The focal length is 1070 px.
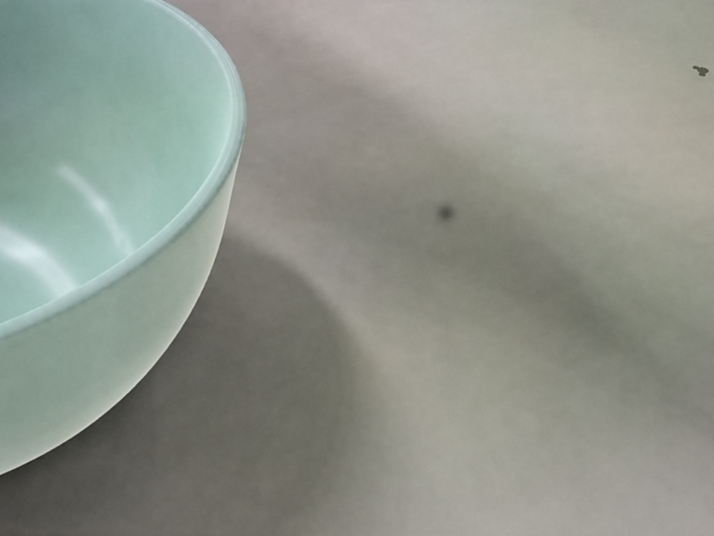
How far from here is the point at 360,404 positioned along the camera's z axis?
0.698 feet

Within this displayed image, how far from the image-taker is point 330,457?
7.95 inches

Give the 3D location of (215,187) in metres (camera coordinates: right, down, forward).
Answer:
(-0.022, -0.013, 0.170)

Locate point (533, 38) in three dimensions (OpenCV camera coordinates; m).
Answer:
(0.055, -0.071, 0.335)

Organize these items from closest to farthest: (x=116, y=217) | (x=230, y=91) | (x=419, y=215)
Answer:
(x=230, y=91)
(x=116, y=217)
(x=419, y=215)

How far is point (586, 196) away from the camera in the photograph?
27.0cm

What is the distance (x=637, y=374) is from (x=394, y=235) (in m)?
0.066

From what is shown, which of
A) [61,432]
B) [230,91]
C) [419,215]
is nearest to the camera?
[61,432]

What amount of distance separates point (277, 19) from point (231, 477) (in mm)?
185

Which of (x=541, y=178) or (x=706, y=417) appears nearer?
(x=706, y=417)

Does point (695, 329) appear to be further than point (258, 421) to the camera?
Yes

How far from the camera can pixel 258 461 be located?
0.201 m

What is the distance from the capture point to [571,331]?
231mm

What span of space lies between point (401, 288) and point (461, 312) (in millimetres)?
15

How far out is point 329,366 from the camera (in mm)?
221

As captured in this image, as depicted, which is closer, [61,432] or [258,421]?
[61,432]

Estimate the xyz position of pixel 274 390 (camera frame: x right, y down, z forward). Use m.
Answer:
(-0.017, 0.025, 0.215)

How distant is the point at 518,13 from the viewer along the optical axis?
348 millimetres

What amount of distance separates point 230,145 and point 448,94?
14.0cm

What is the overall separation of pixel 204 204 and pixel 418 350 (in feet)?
0.245

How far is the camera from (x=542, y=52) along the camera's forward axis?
32.8 cm

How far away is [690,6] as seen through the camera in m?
0.355

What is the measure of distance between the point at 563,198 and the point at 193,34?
106 millimetres
